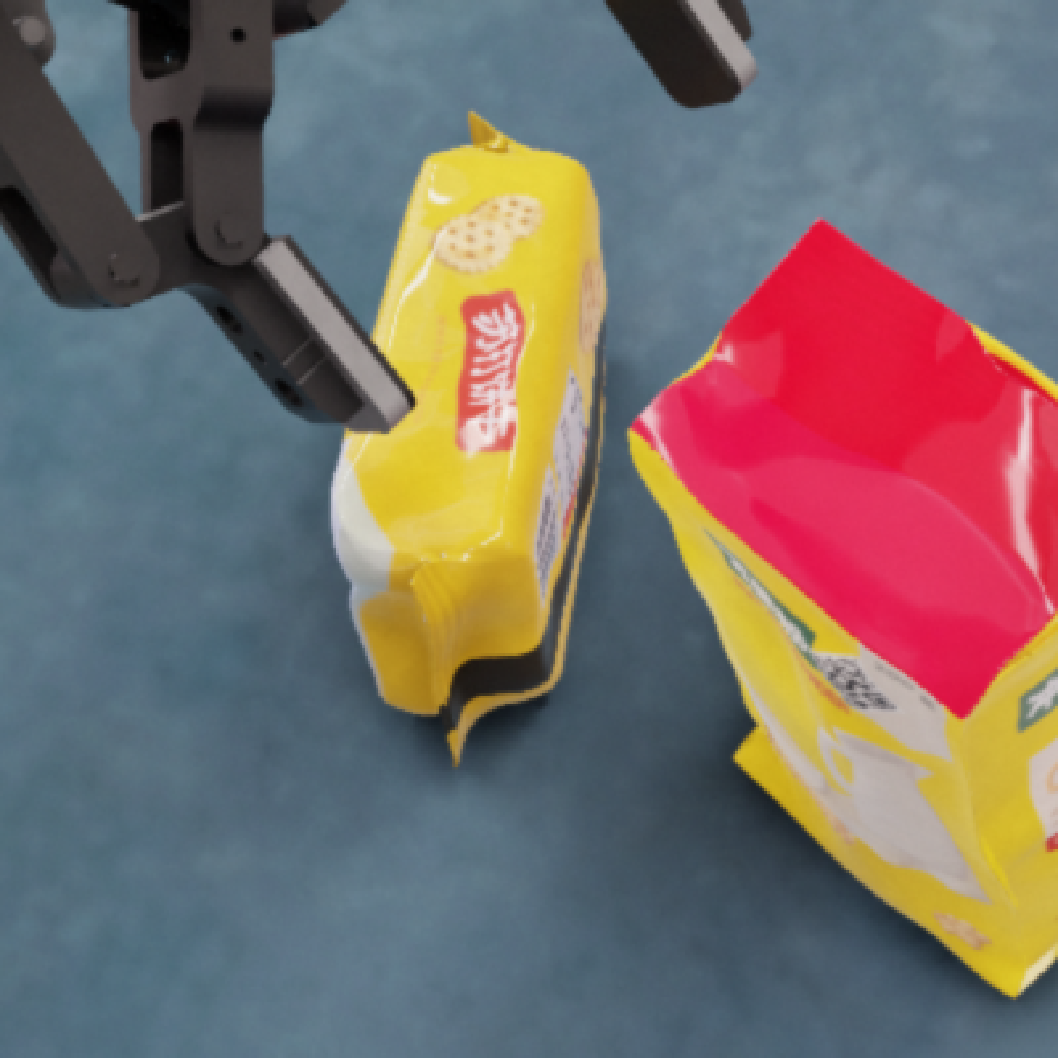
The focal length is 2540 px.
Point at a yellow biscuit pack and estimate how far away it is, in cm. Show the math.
Location: (493, 231)
Edge pixels: (421, 713), (526, 148)
Span in pixels = sqrt((526 - 421)**2 + (713 - 148)**2) = 575 px
True span ~ 15.0 cm
Depth = focal length * true span / span in pixels = 2540 * 15.0 / 575 = 66.3 cm
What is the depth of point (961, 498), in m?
0.502
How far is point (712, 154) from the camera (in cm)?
78.3
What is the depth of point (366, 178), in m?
0.792
